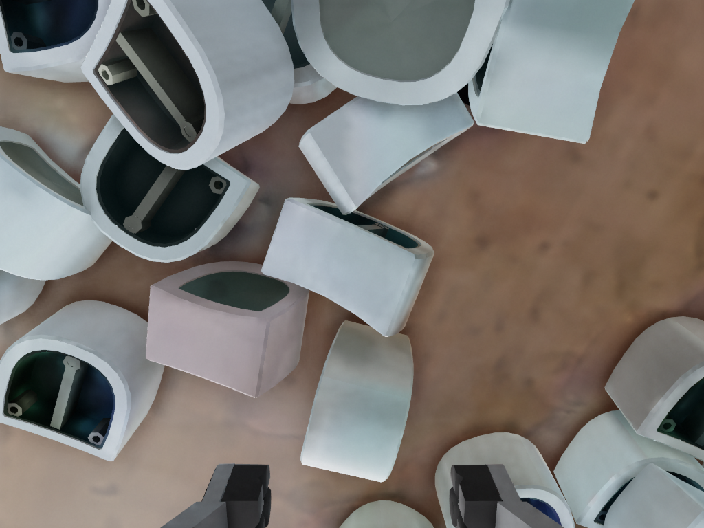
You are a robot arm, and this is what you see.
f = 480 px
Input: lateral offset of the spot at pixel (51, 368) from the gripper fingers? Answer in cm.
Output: left 11.1 cm
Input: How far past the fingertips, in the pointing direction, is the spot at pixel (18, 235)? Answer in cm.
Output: 1.6 cm
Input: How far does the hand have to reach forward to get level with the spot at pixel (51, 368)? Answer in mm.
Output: 36 mm
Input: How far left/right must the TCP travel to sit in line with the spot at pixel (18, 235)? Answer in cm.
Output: left 10.0 cm
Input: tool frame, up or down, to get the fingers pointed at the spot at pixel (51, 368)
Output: up
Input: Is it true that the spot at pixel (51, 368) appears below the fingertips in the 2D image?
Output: no
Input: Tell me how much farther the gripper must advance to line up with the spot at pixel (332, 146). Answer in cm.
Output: 1.2 cm
